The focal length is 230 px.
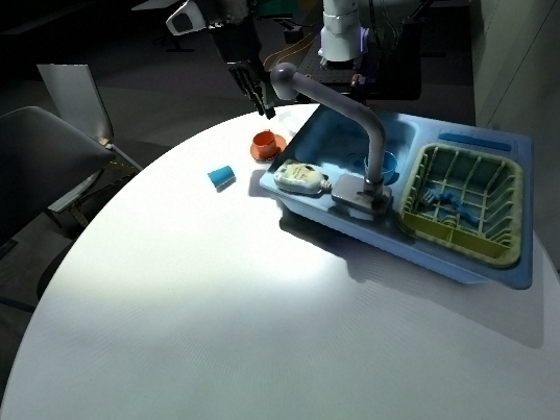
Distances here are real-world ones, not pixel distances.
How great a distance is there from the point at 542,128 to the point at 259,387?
1.40 m

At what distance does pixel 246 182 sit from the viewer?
22.09 inches

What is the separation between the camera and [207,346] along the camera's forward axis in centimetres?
40.1

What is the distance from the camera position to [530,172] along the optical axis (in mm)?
291

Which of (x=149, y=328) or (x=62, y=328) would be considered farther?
(x=62, y=328)

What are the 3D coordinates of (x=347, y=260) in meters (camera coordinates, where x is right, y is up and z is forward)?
(0.124, -0.082, 0.404)

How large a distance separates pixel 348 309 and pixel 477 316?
176 mm

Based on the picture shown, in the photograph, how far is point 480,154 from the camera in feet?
1.04

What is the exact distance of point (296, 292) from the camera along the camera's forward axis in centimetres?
40.2

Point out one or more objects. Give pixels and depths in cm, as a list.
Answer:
- toy dish brush (427, 195): 36.0 cm
- blue strip (466, 138): 34.2 cm
- blue toy sink (329, 157): 48.5 cm
- grey toy faucet (352, 195): 33.5 cm
- yellow green basket (476, 246): 28.3 cm

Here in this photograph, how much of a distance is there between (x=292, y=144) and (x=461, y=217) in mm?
319

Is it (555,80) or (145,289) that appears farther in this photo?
(555,80)

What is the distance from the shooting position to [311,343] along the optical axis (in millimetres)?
360

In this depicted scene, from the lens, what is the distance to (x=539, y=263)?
31.8 cm

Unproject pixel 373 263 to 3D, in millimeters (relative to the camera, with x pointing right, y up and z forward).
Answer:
(164, -85, 389)

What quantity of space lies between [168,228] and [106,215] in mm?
189

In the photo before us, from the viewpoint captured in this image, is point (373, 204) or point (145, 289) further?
point (145, 289)

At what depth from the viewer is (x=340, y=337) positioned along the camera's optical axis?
35.3 centimetres
